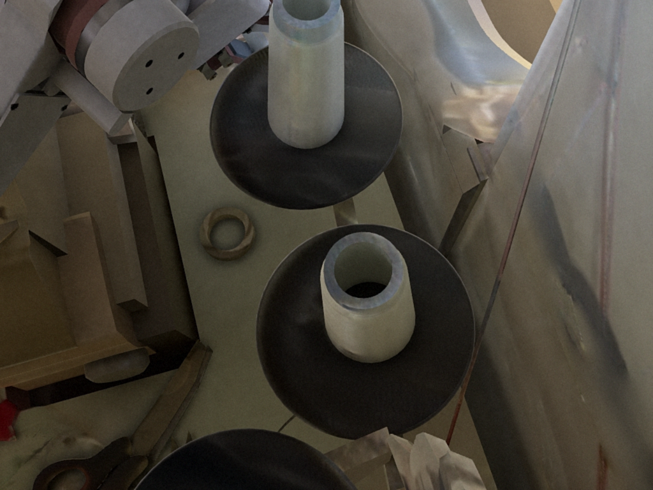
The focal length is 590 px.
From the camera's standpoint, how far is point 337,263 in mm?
255

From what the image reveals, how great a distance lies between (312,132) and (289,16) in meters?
0.093

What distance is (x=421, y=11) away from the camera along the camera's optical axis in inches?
20.64

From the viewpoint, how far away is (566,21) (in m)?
0.301

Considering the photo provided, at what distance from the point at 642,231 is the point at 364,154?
166 mm

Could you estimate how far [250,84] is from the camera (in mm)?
399

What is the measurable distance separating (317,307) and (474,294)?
31.2 cm

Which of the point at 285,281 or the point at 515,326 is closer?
the point at 285,281

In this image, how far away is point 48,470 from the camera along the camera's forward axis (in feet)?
1.798

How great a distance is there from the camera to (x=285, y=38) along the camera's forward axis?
0.287 meters

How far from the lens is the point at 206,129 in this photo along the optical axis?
66.5 cm

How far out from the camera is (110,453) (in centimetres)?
55.1

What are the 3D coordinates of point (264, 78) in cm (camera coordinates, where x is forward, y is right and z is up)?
(40.0, -4.2, 11.3)

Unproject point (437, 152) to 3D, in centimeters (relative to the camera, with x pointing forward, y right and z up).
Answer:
(54.1, 10.1, 8.5)

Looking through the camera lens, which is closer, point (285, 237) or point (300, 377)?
point (300, 377)

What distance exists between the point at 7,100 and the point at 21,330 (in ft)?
0.880

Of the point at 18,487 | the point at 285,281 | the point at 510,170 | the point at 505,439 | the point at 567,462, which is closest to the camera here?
the point at 285,281
